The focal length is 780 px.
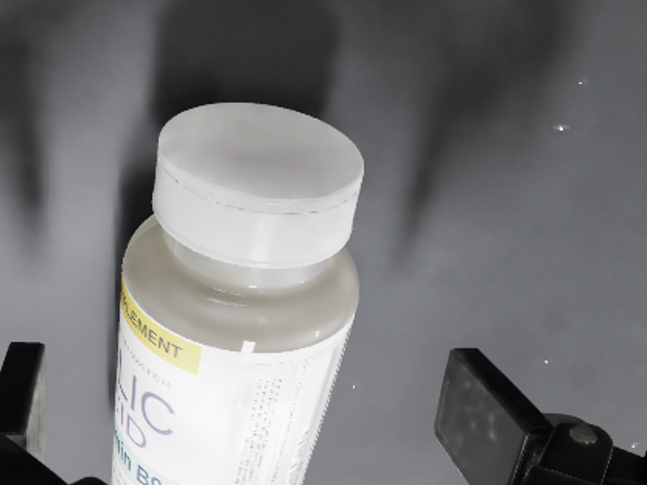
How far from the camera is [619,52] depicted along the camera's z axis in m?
0.185

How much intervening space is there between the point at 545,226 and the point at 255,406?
10.2 centimetres

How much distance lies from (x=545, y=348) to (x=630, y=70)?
0.093m

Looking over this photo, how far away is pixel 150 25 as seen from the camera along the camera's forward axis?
6.04 inches

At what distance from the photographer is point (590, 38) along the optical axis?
181mm

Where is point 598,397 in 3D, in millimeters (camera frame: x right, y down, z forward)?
(99, 53, 265)

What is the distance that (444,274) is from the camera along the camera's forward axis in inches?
8.36

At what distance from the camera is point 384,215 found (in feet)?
0.643

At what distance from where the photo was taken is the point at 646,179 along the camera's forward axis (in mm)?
211

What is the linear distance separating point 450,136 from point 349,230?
0.050 m

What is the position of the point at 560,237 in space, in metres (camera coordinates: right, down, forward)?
(0.067, -0.002, 0.215)

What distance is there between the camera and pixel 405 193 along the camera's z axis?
0.194 metres

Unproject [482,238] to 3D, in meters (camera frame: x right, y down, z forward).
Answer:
(0.043, -0.001, 0.208)

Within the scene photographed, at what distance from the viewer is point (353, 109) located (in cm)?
17.7

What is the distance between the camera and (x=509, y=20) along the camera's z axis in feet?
0.568
